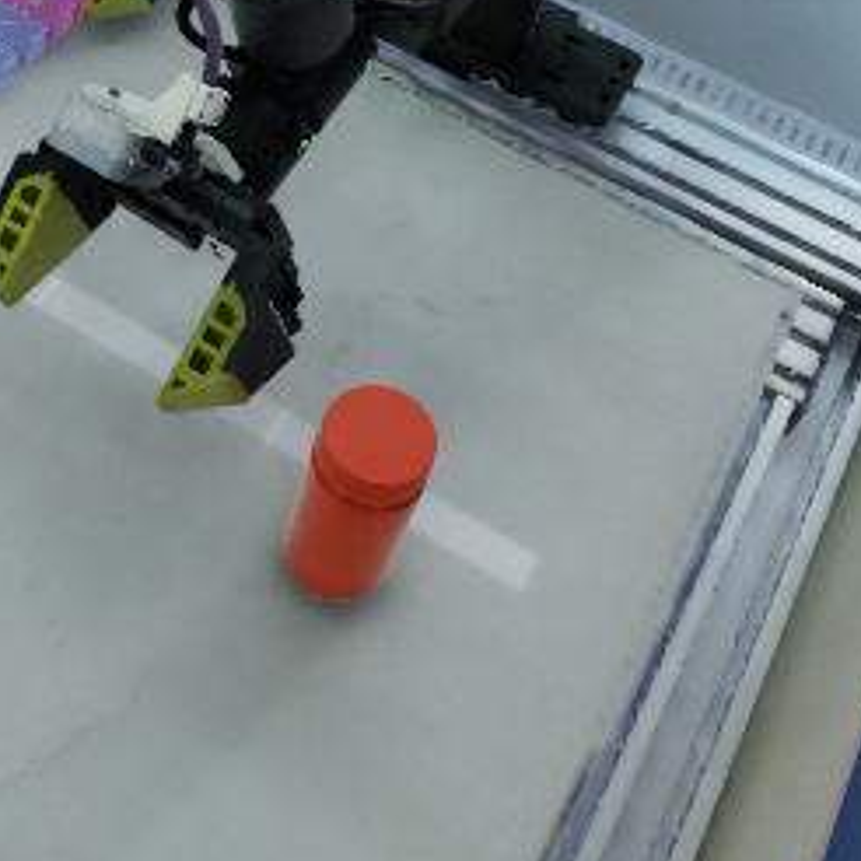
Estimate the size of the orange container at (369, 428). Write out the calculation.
Real size ≈ 5.1 cm
Opposite edges: (322, 418), (429, 472)
Size in pixels = √((429 − 322)² + (472 − 418)²) = 120 px
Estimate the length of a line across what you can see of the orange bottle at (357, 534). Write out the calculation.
Real size ≈ 4.9 cm
Opposite edges: (294, 511), (395, 549)
Size in pixels = √((395 − 294)² + (549 − 511)²) = 108 px
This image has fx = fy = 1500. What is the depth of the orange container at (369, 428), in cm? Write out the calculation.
Distance from the camera = focal length × real size / size in pixels = 1500 × 5.1 / 120 = 63.7 cm
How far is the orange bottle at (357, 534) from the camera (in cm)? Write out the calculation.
Distance from the camera = focal length × real size / size in pixels = 1500 × 4.9 / 108 = 68.1 cm
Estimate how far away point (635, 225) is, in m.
0.90
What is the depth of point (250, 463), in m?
0.76
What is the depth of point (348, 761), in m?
0.67
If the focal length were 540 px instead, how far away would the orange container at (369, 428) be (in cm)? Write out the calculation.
Distance from the camera = focal length × real size / size in pixels = 540 × 5.1 / 120 = 22.9 cm
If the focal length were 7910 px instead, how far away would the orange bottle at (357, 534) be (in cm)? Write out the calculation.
Distance from the camera = focal length × real size / size in pixels = 7910 × 4.9 / 108 = 358.9 cm
